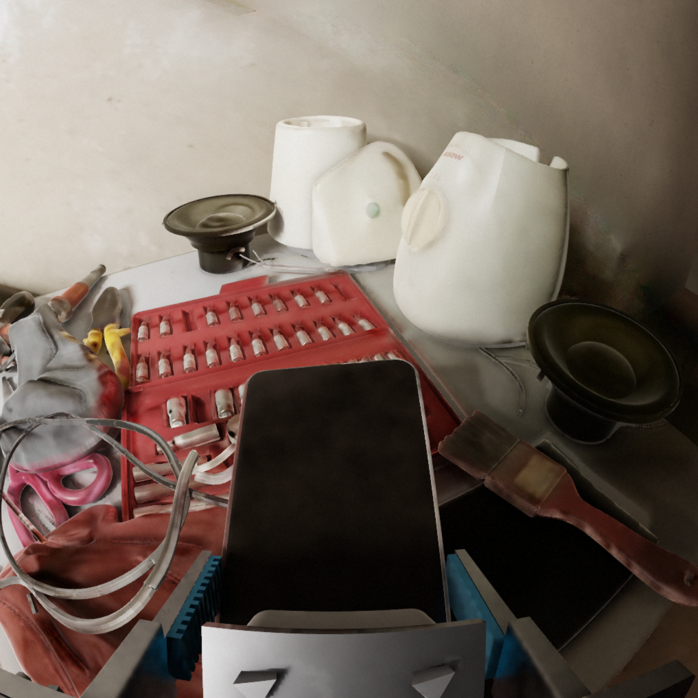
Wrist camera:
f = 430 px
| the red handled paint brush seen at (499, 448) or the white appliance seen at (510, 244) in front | the red handled paint brush |
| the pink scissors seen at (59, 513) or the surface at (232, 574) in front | the surface at (232, 574) |
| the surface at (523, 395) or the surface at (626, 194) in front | the surface at (523, 395) |
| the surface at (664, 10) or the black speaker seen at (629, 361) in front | the black speaker seen at (629, 361) |
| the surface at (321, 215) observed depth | 0.456 m |
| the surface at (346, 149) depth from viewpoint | 0.451 m |
